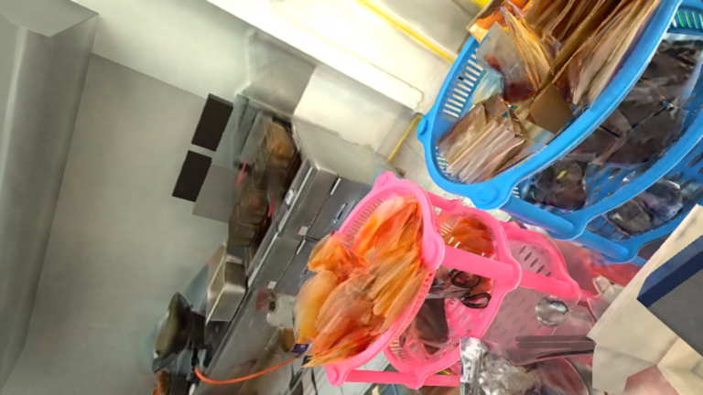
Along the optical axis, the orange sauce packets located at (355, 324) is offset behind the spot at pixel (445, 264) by 2.8 inches.
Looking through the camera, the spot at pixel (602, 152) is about 16.5 inches away.
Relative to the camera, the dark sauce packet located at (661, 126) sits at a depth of 14.8 inches.
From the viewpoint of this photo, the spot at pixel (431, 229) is 15.9 inches away.
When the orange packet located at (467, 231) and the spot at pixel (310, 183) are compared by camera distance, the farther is the spot at pixel (310, 183).
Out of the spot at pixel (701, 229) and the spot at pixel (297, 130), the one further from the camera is the spot at pixel (297, 130).
